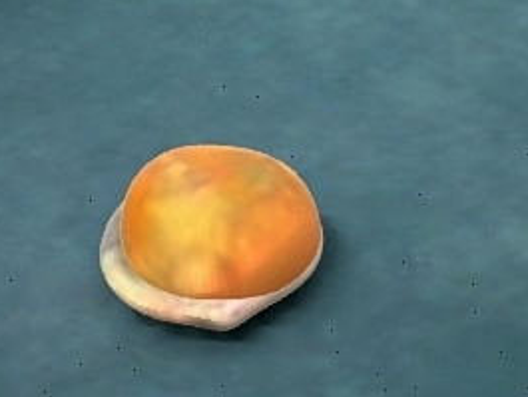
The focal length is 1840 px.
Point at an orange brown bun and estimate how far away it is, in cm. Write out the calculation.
Position in the image: (192, 204)
Endpoints: (197, 327), (229, 145)
Size in pixels = √((229 - 197)² + (327 - 145)²) = 185 px
Physical size ≈ 7.6 cm
Distance = focal length × physical size / size in pixels = 1840 × 7.6 / 185 = 75.6 cm
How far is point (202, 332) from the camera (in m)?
0.750
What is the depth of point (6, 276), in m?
0.781
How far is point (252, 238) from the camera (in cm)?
73.0
